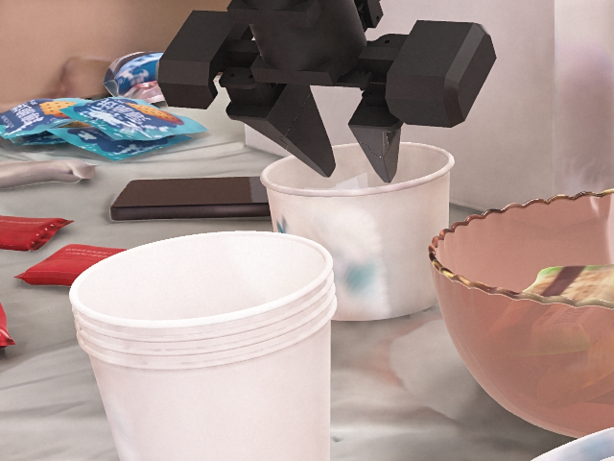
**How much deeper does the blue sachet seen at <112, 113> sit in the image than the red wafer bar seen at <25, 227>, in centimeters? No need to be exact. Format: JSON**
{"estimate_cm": 20}

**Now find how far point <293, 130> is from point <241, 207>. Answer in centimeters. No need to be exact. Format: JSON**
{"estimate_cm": 22}

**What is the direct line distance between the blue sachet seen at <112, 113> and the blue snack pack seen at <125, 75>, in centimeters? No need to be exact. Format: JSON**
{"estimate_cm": 15}

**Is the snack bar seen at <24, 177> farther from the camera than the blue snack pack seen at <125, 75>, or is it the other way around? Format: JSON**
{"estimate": "blue snack pack"}

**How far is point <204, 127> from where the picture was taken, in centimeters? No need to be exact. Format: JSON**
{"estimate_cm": 146}

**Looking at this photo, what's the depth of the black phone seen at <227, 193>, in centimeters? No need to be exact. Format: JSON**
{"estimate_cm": 126}

